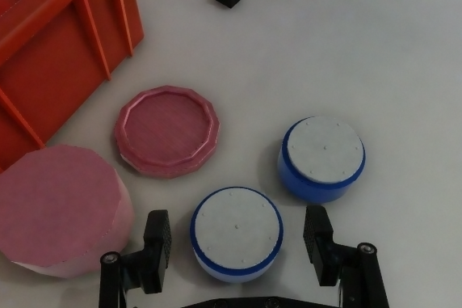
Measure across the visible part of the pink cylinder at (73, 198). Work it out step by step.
Real size ≈ 5.8 cm
Opposite edges: (11, 261), (108, 164)
Apparent size = √((108 - 11)² + (261 - 164)²) = 137 px
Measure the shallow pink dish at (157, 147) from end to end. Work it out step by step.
Real size ≈ 5.8 cm
Opposite edges: (118, 147), (217, 116)
Apparent size = √((217 - 118)² + (147 - 116)²) = 104 px
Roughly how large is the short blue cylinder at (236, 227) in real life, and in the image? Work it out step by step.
Real size ≈ 4.5 cm
Opposite edges: (236, 186), (236, 282)
Apparent size = 282 - 186 = 96 px
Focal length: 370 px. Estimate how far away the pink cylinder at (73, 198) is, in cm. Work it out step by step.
Distance = focal length · real size / apparent size = 370 · 5.8 / 137 = 15.7 cm
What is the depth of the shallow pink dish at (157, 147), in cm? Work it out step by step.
Distance = focal length · real size / apparent size = 370 · 5.8 / 104 = 20.6 cm
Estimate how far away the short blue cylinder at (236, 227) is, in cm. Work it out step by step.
Distance = focal length · real size / apparent size = 370 · 4.5 / 96 = 17.3 cm
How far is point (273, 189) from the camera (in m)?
0.20
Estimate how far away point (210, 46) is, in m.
0.24
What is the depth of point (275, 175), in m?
0.21
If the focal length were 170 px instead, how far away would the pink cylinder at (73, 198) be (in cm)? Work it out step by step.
Distance = focal length · real size / apparent size = 170 · 5.8 / 137 = 7.2 cm
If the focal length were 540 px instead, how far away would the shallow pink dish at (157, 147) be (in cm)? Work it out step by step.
Distance = focal length · real size / apparent size = 540 · 5.8 / 104 = 30.1 cm
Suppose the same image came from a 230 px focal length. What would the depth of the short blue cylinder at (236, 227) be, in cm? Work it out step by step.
Distance = focal length · real size / apparent size = 230 · 4.5 / 96 = 10.8 cm
